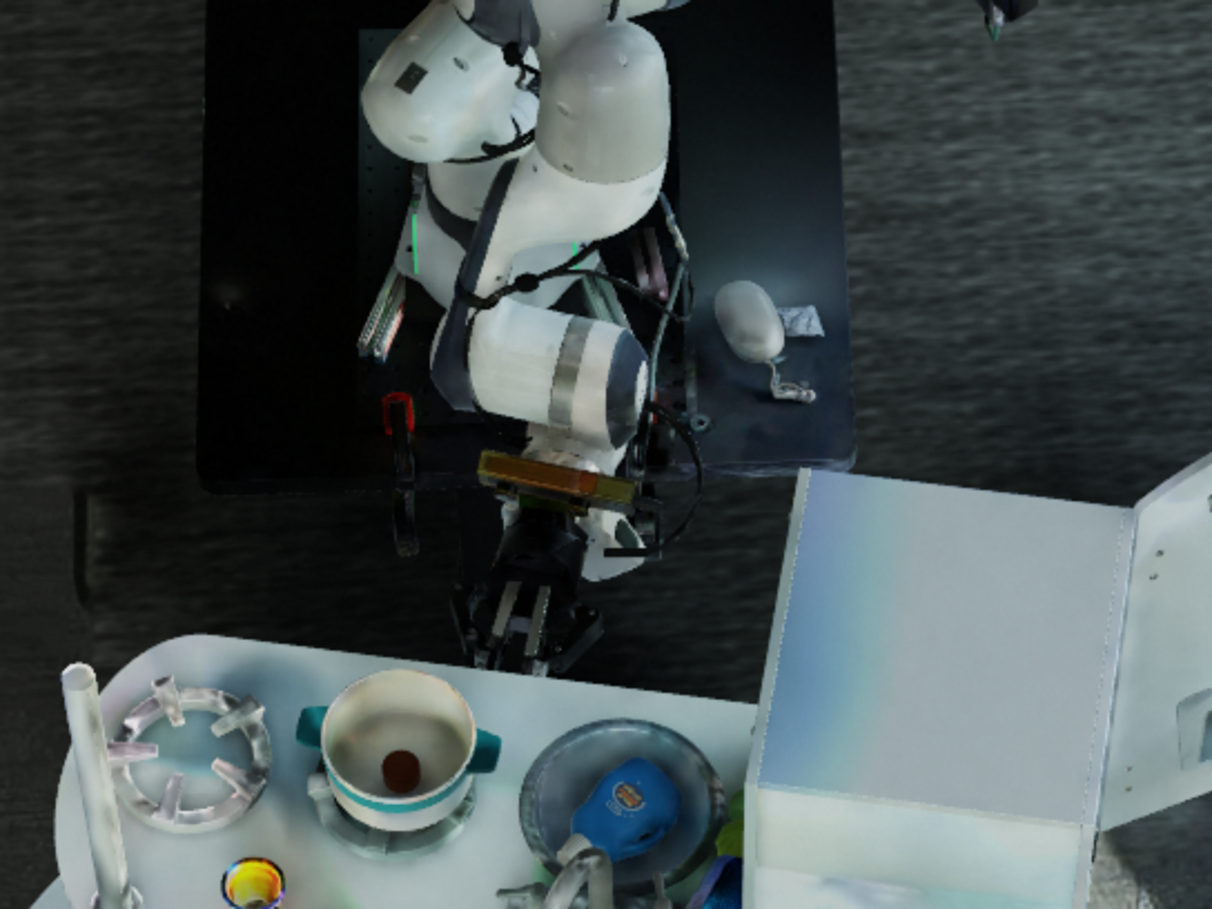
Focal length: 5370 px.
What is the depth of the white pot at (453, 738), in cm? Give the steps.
Actual size ≈ 13.1 cm
Edges: (345, 688), (454, 808)
Apparent size = √((454 − 345)² + (808 − 688)²) = 162 px
Depth = focal length × actual size / apparent size = 5370 × 13.1 / 162 = 434.2 cm
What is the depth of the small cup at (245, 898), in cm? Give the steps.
Actual size ≈ 4.8 cm
Edges: (222, 898), (282, 898)
Apparent size = 282 − 222 = 60 px
Depth = focal length × actual size / apparent size = 5370 × 4.8 / 60 = 429.6 cm
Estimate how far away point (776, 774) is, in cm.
392.0
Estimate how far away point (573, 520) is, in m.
4.57
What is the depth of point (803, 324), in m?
4.93
